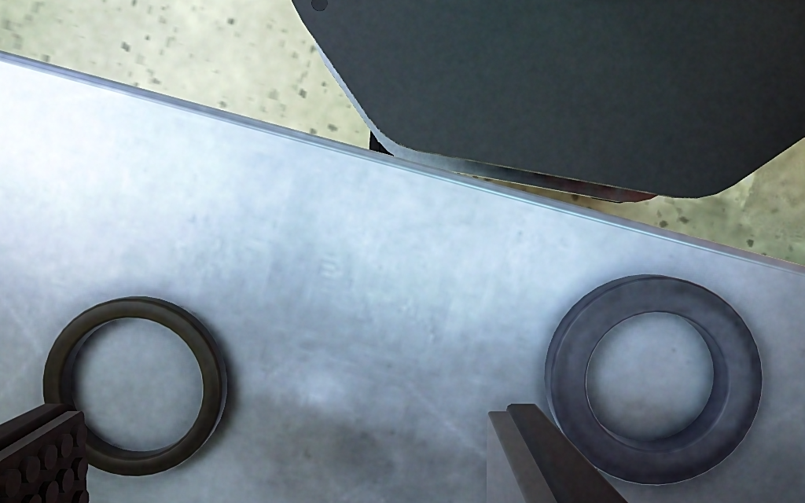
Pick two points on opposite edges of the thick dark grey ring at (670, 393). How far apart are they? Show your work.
True size ≈ 4.2 cm
Opposite edges: (577, 301), (731, 454)
Size in pixels = √((731 - 577)² + (454 - 301)²) = 217 px
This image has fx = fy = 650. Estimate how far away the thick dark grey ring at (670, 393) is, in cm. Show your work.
Distance = focal length · true size / size in pixels = 650 · 4.2 / 217 = 12.6 cm
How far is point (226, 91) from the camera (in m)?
0.913
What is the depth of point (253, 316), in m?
0.132
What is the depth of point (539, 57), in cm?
51.7
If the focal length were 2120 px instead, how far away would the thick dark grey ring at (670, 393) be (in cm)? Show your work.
Distance = focal length · true size / size in pixels = 2120 · 4.2 / 217 = 41.0 cm
